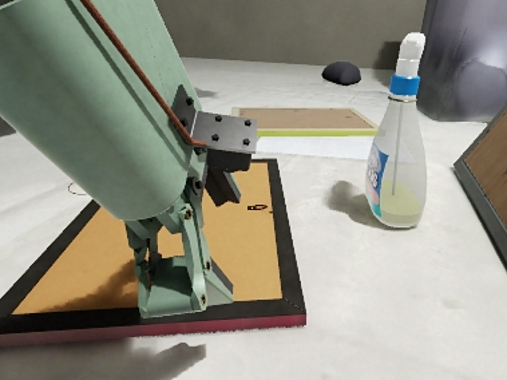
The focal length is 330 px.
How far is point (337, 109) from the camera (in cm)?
95.5
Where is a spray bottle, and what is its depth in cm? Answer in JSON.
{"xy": [395, 143], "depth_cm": 37.4}
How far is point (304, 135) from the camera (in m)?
0.73
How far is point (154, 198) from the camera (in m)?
0.15
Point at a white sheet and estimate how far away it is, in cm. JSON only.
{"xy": [363, 143], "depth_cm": 70.4}
